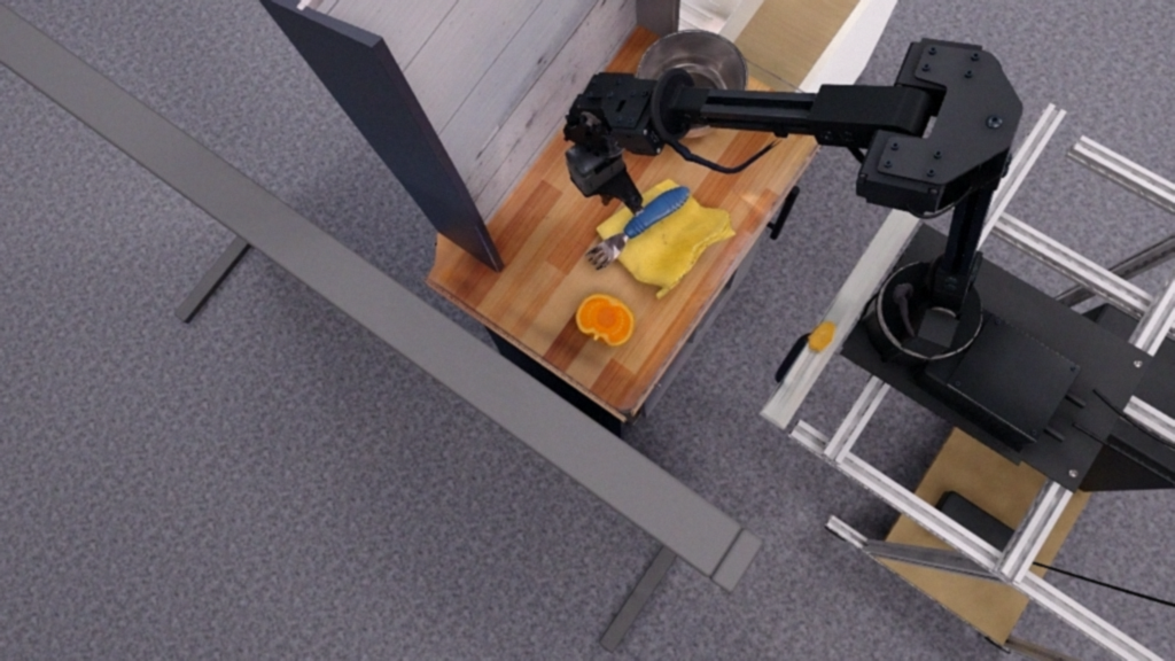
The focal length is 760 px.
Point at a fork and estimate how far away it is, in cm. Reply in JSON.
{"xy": [633, 226], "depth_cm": 81.3}
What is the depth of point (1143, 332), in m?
0.766
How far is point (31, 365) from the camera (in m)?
1.505
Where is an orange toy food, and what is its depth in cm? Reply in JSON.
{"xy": [592, 319], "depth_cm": 78.5}
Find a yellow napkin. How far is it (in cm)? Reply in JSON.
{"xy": [676, 250], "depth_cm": 80.2}
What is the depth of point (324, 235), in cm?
60.6
